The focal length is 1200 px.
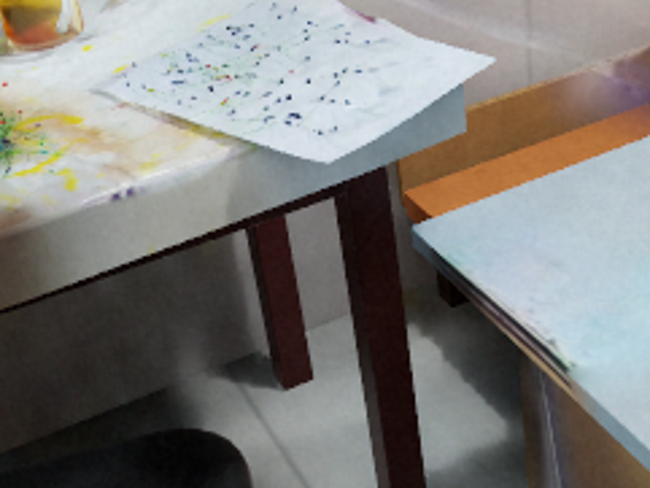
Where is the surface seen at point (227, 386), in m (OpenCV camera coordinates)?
(-0.119, 0.178, 1.543)

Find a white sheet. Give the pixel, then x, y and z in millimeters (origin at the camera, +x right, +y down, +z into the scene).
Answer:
(211, 74), at (-97, -149, 1045)

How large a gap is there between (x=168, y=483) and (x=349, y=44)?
40.6 cm

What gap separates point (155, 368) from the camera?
1.539m

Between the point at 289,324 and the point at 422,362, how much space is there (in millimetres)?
182

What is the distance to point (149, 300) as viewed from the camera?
4.888ft

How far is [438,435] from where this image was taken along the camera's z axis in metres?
1.411

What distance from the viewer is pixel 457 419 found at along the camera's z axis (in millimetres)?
1429

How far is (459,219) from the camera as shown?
1.069 m

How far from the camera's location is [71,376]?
58.77 inches

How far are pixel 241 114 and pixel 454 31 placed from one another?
0.602m

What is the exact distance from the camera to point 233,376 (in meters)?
1.559

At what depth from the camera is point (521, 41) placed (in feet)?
5.073

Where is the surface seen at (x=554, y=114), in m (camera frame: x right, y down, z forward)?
(0.314, -0.177, 1.605)
